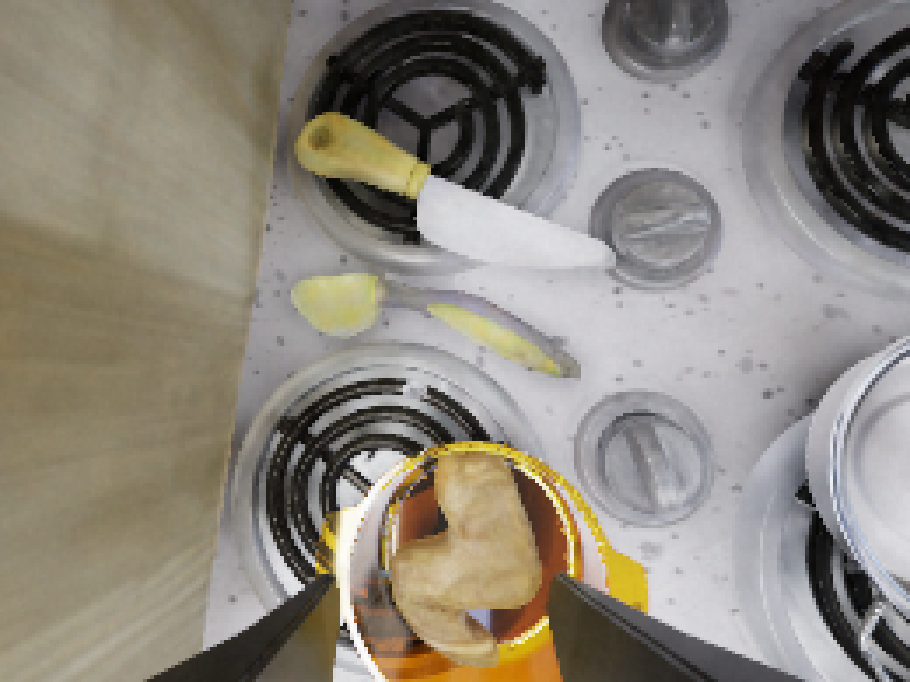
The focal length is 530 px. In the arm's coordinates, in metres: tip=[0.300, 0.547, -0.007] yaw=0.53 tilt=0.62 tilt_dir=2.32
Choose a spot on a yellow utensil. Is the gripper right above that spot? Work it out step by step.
Yellow utensil: pixel (344, 295)
Going straight down, the gripper lands at: (466, 501)
Error right in the picture ≈ -0.055 m
Error up in the picture ≈ 0.080 m
Picture right, in the arm's axes = (cos(yaw), sin(yaw)) = (cos(0.53), sin(0.53)) = (0.863, 0.506)
Picture up, in the arm's axes = (-sin(yaw), cos(yaw)) = (-0.506, 0.863)
Move = error right × picture right + error up × picture up = -0.055 × (0.863, 0.506) + 0.080 × (-0.506, 0.863) = (-0.088, 0.041) m
Goal = tip + move = (0.300, 0.547) + (-0.088, 0.041) = (0.212, 0.588) m
Length of the move = √((-0.088)² + 0.041²) = 0.097 m
Lined up (within 0.02 m)? 0.097 ≥ 0.02, so no
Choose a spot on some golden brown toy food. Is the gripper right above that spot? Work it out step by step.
Golden brown toy food: pixel (470, 547)
Going straight down, the gripper lands at: (466, 501)
Error right in the picture ≈ 0.001 m
Error up in the picture ≈ -0.016 m
Picture right, in the arm's axes = (cos(yaw), sin(yaw)) = (cos(0.53), sin(0.53)) = (0.863, 0.506)
Picture up, in the arm's axes = (-sin(yaw), cos(yaw)) = (-0.506, 0.863)
Move = error right × picture right + error up × picture up = 0.001 × (0.863, 0.506) + (-0.016) × (-0.506, 0.863) = (0.009, -0.013) m
Goal = tip + move = (0.300, 0.547) + (0.009, -0.013) = (0.309, 0.534) m
Length of the move = √(0.009² + (-0.013)²) = 0.016 m
Lined up (within 0.02 m)? 0.016 < 0.02, so yes
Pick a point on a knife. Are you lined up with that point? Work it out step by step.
Knife: pixel (351, 145)
Going straight down, the gripper lands at: (466, 501)
Error right in the picture ≈ -0.045 m
Error up in the picture ≈ 0.137 m
Picture right, in the arm's axes = (cos(yaw), sin(yaw)) = (cos(0.53), sin(0.53)) = (0.863, 0.506)
Picture up, in the arm's axes = (-sin(yaw), cos(yaw)) = (-0.506, 0.863)
Move = error right × picture right + error up × picture up = -0.045 × (0.863, 0.506) + 0.137 × (-0.506, 0.863) = (-0.108, 0.095) m
Goal = tip + move = (0.300, 0.547) + (-0.108, 0.095) = (0.192, 0.642) m
Length of the move = √((-0.108)² + 0.095²) = 0.144 m
Lined up (within 0.02 m)? 0.144 ≥ 0.02, so no
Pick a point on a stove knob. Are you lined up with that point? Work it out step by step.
Stove knob: pixel (652, 243)
Going straight down, the gripper lands at: (466, 501)
Error right in the picture ≈ 0.075 m
Error up in the picture ≈ 0.097 m
Picture right, in the arm's axes = (cos(yaw), sin(yaw)) = (cos(0.53), sin(0.53)) = (0.863, 0.506)
Picture up, in the arm's axes = (-sin(yaw), cos(yaw)) = (-0.506, 0.863)
Move = error right × picture right + error up × picture up = 0.075 × (0.863, 0.506) + 0.097 × (-0.506, 0.863) = (0.016, 0.122) m
Goal = tip + move = (0.300, 0.547) + (0.016, 0.122) = (0.316, 0.669) m
Length of the move = √(0.016² + 0.122²) = 0.123 m
Lined up (within 0.02 m)? 0.123 ≥ 0.02, so no
